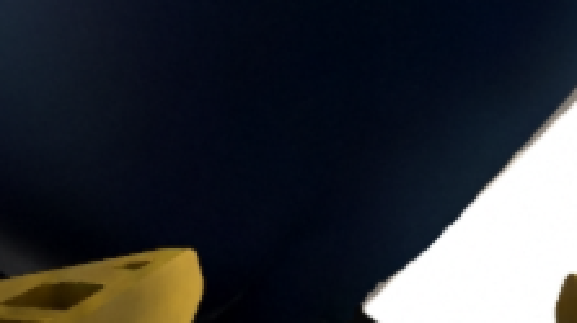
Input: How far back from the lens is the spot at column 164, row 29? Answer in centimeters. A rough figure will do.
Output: Measured from the camera, the spot at column 164, row 29 is 26 centimetres away.
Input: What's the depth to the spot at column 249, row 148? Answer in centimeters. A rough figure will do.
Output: Measured from the camera, the spot at column 249, row 148 is 25 centimetres away.
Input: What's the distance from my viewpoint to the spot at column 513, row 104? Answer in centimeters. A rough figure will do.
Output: In camera coordinates, the spot at column 513, row 104 has a depth of 24 centimetres.
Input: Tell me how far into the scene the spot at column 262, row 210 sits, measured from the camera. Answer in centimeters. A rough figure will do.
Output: From the lens, the spot at column 262, row 210 is about 25 centimetres away.
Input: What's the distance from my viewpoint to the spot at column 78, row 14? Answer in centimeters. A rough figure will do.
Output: Measured from the camera, the spot at column 78, row 14 is 26 centimetres away.
